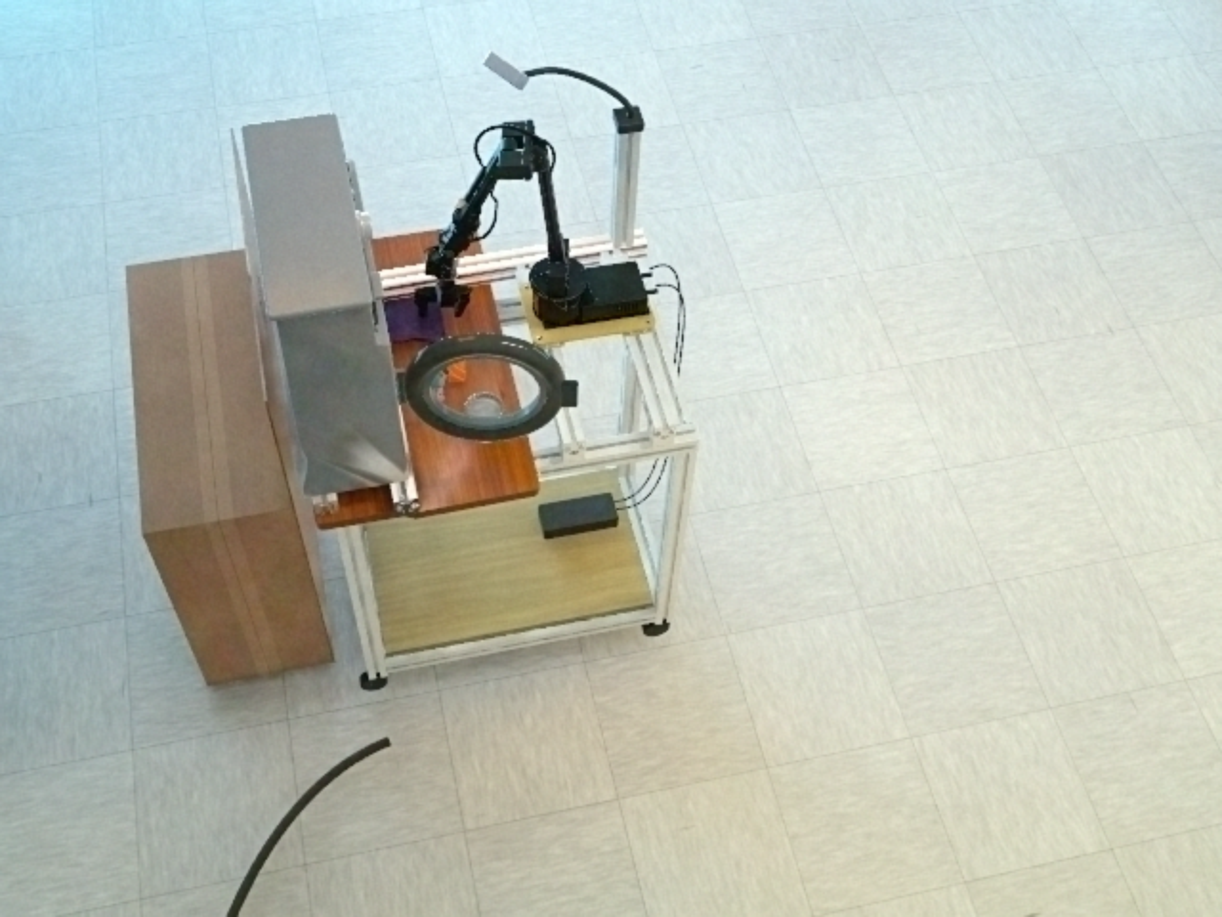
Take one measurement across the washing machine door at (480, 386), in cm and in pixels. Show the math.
Physical size ≈ 27.0 cm
Edge pixels: (399, 386), (578, 386)
Size in pixels = 578 − 399 = 179 px
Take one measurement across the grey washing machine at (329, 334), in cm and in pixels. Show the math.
Physical size ≈ 57.5 cm
Edge pixels: (290, 118), (358, 488)
Size in pixels = √((358 − 290)² + (488 − 118)²) = 376 px
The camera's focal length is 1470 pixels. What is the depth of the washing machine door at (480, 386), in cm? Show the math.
Depth = focal length × physical size ÷ size in pixels = 1470 × 27.0 ÷ 179 = 221.7 cm
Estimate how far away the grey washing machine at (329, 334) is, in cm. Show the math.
Depth = focal length × physical size ÷ size in pixels = 1470 × 57.5 ÷ 376 = 224.8 cm
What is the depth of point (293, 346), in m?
2.04
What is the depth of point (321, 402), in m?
2.15
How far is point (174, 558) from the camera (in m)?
2.59
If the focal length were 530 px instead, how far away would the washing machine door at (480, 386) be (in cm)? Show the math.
Depth = focal length × physical size ÷ size in pixels = 530 × 27.0 ÷ 179 = 79.9 cm
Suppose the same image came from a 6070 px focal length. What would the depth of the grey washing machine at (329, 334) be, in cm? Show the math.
Depth = focal length × physical size ÷ size in pixels = 6070 × 57.5 ÷ 376 = 928.3 cm
